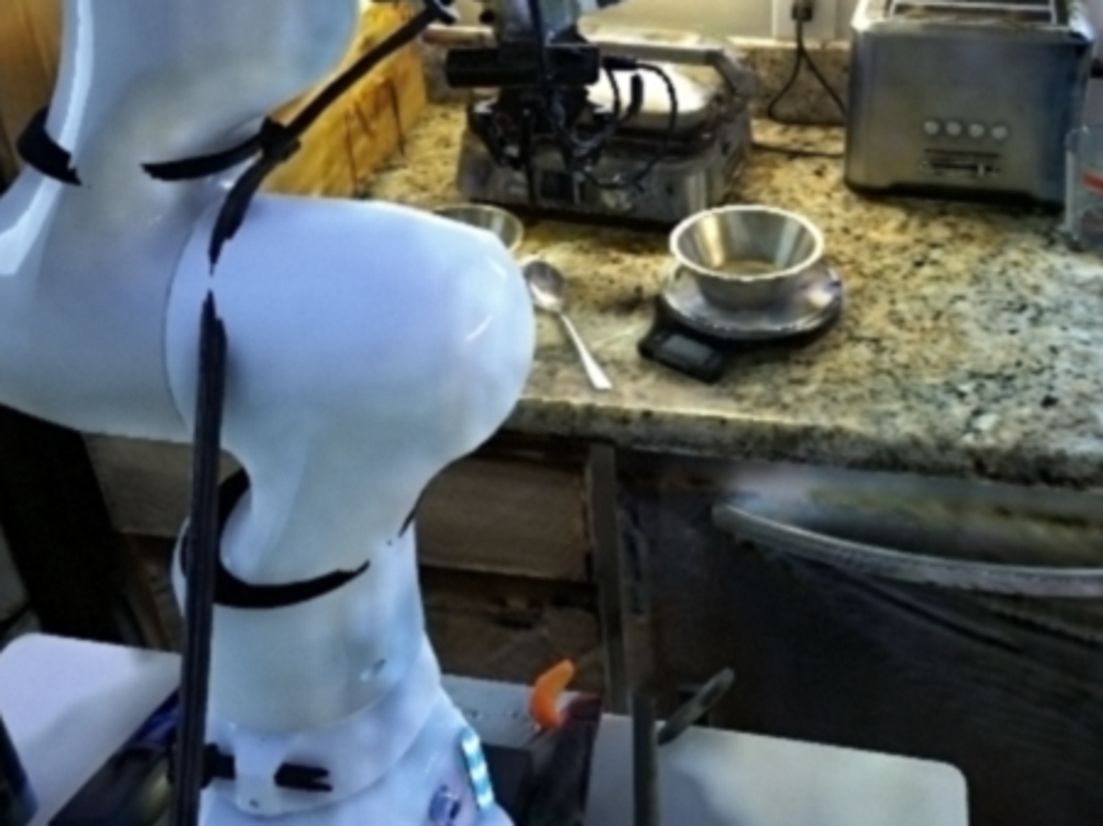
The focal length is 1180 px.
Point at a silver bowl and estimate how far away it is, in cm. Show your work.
Location: (778, 248)
Opposite edges: (675, 257), (818, 257)
Size in pixels = 818 - 675 = 143 px
True size ~ 12.6 cm
Distance = focal length * true size / size in pixels = 1180 * 12.6 / 143 = 104.0 cm
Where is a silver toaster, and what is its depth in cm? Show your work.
Location: (1018, 54)
Opposite edges: (846, 86), (1085, 101)
Size in pixels = sqrt((1085 - 846)**2 + (101 - 86)**2) = 239 px
True size ~ 24.5 cm
Distance = focal length * true size / size in pixels = 1180 * 24.5 / 239 = 121.0 cm
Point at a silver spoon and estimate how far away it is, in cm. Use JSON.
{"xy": [551, 279], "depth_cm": 115.0}
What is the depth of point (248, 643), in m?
0.525
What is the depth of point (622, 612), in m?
1.151
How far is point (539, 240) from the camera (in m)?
1.245
